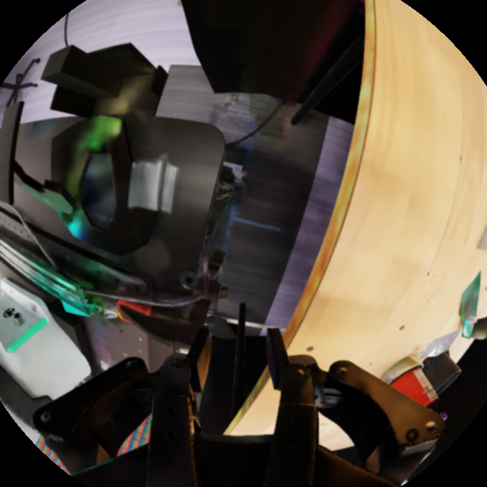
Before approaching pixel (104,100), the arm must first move 13.4 cm to the left and 20.0 cm up.
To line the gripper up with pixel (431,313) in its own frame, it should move 26.7 cm to the right and 4.2 cm down.
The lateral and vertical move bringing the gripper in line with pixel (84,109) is 15.0 cm to the left and 18.8 cm up.
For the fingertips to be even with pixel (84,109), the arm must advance 1.8 cm.
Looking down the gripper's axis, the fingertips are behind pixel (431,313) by 5.8 cm.
